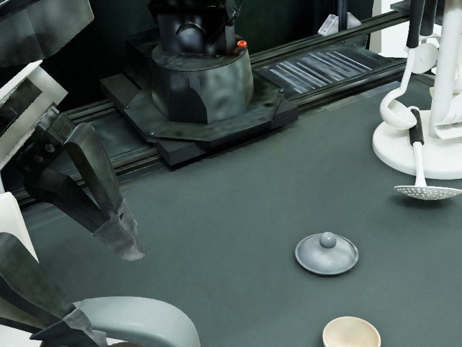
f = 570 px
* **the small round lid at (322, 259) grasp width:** 4 cm
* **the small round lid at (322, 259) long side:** 6 cm
